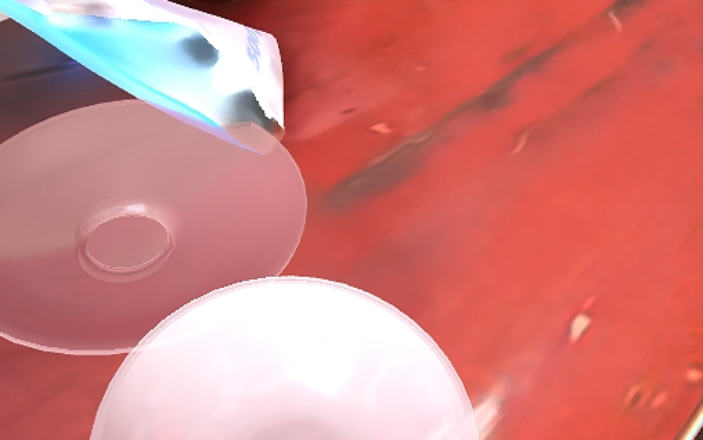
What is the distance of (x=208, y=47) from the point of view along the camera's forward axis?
36.6cm

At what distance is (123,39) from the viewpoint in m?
0.353

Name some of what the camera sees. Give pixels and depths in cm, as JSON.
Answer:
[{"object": "translucent round lid", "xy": [108, 193], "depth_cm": 38.0}]

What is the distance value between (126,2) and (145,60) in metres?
0.027

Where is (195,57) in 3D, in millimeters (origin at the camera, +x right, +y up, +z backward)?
(-74, 78, -367)

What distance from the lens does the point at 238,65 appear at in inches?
14.94

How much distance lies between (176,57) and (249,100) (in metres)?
0.043

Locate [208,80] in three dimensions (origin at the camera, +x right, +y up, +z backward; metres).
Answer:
(-0.070, 0.068, -0.375)

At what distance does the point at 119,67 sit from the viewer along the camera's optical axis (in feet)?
1.183

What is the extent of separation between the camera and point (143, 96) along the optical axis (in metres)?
0.394

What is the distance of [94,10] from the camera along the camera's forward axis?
1.136ft

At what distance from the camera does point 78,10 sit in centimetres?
34.4

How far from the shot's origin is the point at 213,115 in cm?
39.0
